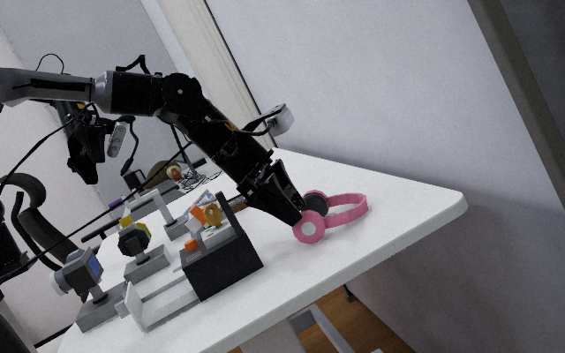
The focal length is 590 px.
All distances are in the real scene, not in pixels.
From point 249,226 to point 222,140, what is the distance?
0.336m

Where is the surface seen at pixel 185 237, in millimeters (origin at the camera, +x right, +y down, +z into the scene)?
(-206, 131, 1257)

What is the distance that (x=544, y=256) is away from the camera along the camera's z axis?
0.699 meters

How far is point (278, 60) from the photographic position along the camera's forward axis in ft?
4.733

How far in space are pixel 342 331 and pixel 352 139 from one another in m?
1.151

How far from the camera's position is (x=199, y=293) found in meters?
0.813

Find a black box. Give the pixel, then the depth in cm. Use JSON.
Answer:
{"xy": [229, 253], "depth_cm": 81.6}

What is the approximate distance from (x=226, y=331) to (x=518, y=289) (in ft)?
1.358

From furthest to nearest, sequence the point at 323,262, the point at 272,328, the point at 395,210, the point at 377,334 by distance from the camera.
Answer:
the point at 377,334 → the point at 272,328 → the point at 395,210 → the point at 323,262

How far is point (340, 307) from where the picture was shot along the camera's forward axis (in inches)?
92.00

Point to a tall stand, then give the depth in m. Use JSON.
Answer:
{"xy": [177, 232], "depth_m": 1.282}

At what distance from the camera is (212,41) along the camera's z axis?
240.5 centimetres

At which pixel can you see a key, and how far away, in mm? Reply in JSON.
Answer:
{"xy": [211, 219], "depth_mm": 854}

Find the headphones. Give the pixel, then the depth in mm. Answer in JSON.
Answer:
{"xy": [309, 226], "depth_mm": 813}

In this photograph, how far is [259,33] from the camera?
1487mm

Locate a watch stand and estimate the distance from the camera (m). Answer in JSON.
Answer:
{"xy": [140, 269], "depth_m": 1.082}

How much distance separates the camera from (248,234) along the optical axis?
3.405ft

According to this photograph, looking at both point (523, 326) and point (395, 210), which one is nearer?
point (395, 210)

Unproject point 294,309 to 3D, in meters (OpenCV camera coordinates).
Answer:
(0.014, 0.154, 0.684)

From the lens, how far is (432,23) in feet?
2.183

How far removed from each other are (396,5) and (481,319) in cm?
58.2
